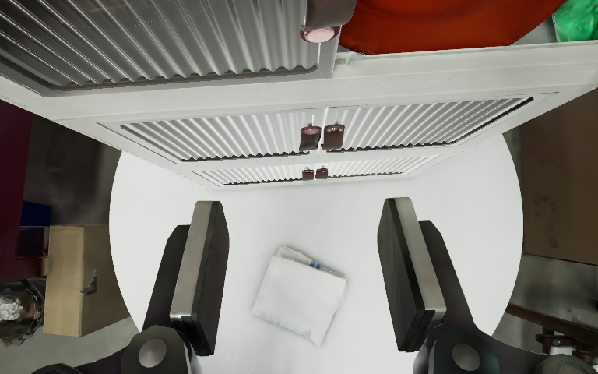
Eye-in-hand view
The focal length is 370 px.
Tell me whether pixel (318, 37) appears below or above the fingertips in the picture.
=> Above.
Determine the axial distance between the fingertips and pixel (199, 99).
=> Roughly 16.4 cm.
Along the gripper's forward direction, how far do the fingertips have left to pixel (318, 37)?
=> Roughly 11.2 cm.
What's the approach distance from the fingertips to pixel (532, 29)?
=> Roughly 19.0 cm.
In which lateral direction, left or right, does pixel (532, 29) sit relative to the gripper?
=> Right.
